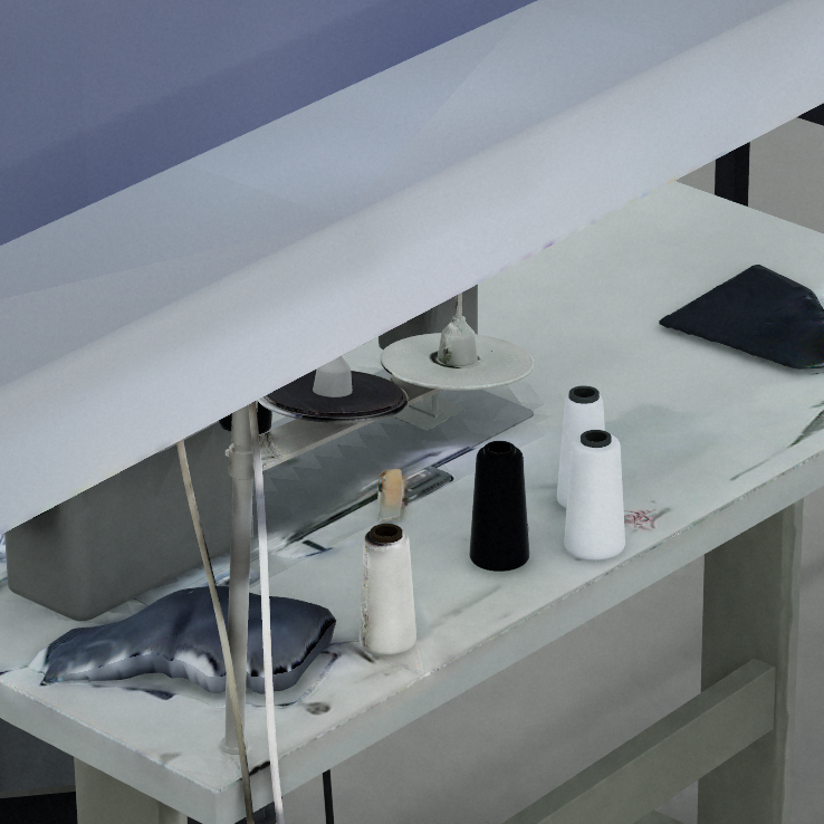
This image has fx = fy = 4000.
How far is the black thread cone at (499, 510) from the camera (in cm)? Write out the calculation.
Physical span ≈ 11.8 cm
Opposite edges: (499, 441), (499, 571)
Span in pixels = 571 - 441 = 130 px
Distance = focal length * physical span / span in pixels = 4000 * 11.8 / 130 = 363.1 cm
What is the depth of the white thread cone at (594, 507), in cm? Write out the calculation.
Physical span ≈ 11.8 cm
Opposite edges: (594, 430), (594, 559)
Span in pixels = 559 - 430 = 129 px
Distance = focal length * physical span / span in pixels = 4000 * 11.8 / 129 = 365.9 cm
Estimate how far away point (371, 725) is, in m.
3.408
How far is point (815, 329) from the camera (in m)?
4.028
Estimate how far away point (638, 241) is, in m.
4.240
